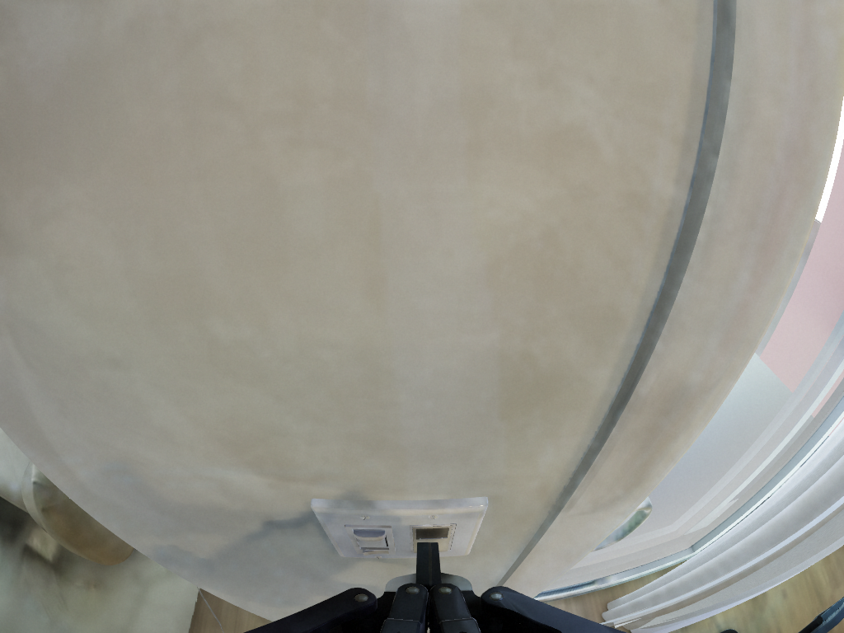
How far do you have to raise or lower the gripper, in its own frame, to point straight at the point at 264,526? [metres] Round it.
It's 0.05 m down.
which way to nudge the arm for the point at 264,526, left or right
Pretty sure it's left.
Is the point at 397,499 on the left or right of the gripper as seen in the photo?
I'd say left.
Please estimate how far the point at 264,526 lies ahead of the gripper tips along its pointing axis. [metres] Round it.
0.11 m or so.
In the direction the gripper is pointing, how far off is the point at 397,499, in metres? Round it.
0.07 m from the fingertips.
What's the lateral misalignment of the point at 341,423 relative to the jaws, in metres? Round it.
Approximately 0.04 m left.
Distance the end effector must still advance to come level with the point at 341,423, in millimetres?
Approximately 9 mm.
